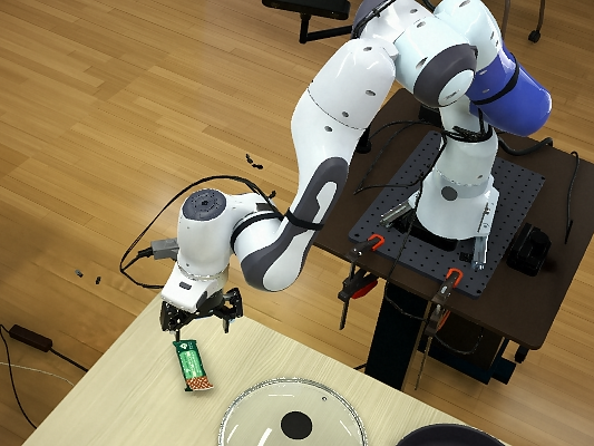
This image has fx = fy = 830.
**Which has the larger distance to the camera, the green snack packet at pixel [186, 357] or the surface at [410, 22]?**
The green snack packet at pixel [186, 357].

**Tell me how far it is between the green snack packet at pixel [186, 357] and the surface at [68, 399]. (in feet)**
0.8 feet.

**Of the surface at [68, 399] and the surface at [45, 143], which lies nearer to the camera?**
The surface at [68, 399].

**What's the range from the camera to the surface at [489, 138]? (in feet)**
5.3 feet.

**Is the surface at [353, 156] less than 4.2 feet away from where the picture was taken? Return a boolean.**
False

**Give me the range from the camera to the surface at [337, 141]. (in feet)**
4.1 feet.

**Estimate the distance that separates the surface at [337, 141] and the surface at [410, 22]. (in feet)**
0.7 feet.

